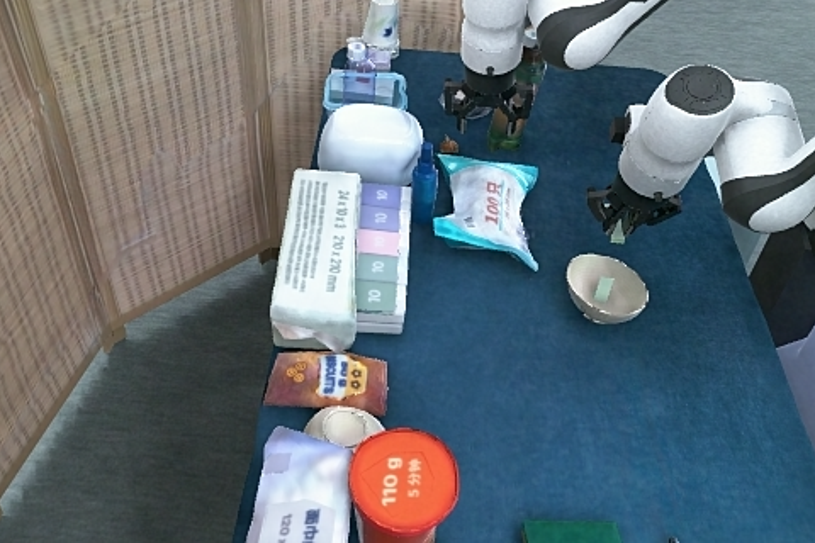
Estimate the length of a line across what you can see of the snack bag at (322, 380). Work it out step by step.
Real size ≈ 15.3 cm
Edges: (270, 375), (386, 386)
Size in pixels = √((386 − 270)² + (386 − 375)²) = 117 px
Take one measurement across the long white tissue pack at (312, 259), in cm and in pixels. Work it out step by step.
Real size ≈ 10.7 cm
Edges: (278, 259), (354, 261)
Size in pixels = √((354 − 278)² + (261 − 259)²) = 76 px
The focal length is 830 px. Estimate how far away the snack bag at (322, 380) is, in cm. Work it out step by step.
Depth = focal length × real size / size in pixels = 830 × 15.3 / 117 = 108.5 cm
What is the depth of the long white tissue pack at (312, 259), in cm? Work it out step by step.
Depth = focal length × real size / size in pixels = 830 × 10.7 / 76 = 116.9 cm
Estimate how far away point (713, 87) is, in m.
0.916
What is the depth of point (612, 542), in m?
0.924
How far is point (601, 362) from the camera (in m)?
1.151
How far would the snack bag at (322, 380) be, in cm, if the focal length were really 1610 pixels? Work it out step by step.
Depth = focal length × real size / size in pixels = 1610 × 15.3 / 117 = 210.5 cm
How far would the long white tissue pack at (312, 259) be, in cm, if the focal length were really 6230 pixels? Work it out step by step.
Depth = focal length × real size / size in pixels = 6230 × 10.7 / 76 = 877.1 cm
